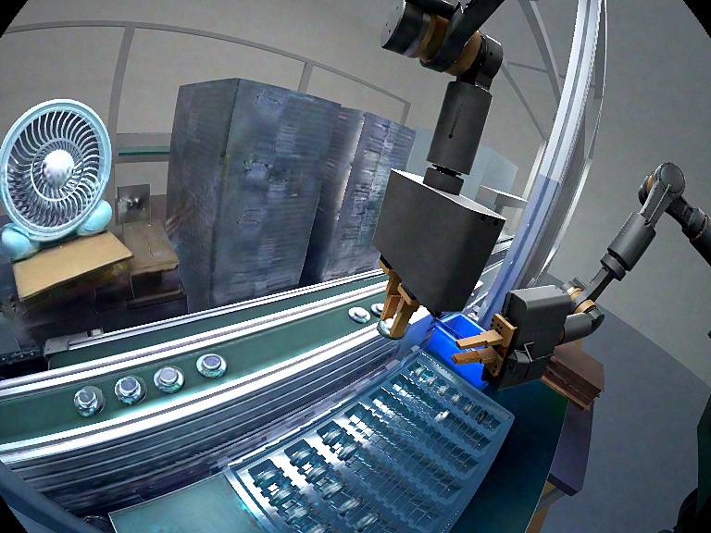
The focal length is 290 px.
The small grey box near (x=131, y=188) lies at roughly 19.5 inches from the camera.
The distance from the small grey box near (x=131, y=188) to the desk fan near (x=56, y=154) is 9.6 inches.
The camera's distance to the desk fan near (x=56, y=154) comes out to 9.9 inches.
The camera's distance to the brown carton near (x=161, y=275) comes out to 17.7 inches.
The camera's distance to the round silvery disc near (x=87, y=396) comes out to 6.4 inches.
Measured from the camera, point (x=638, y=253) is 12.6 inches away.
